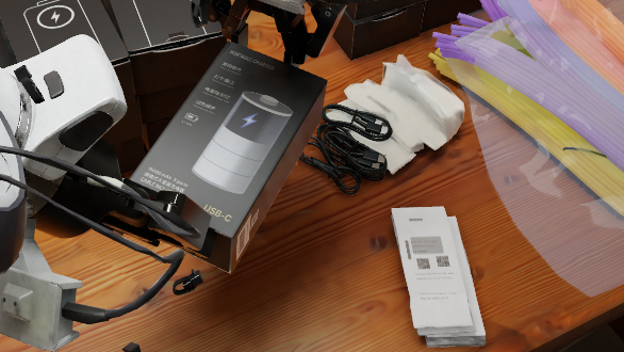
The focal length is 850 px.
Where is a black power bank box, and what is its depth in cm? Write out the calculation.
Pixel: (247, 157)
Edges: (174, 115), (285, 181)
Size in the image = sqrt((285 - 174)^2 + (181 - 115)^2) = 129 px
Real size ≈ 11.2 cm
Depth = focal length * real size / size in the image = 850 * 11.2 / 129 = 73.8 cm
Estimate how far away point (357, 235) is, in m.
0.886
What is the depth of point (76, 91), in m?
0.503
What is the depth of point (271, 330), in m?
0.819
